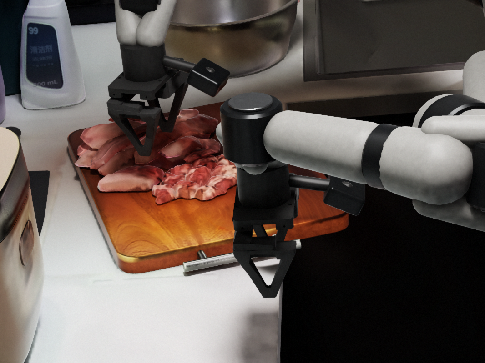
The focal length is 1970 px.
The raw meat slice at pixel (116, 180) — how long is it?
~8 centimeters.
Please give distance of the white spray bottle at pixel (41, 28) from the raw meat slice at pixel (116, 180).
~36 centimeters.
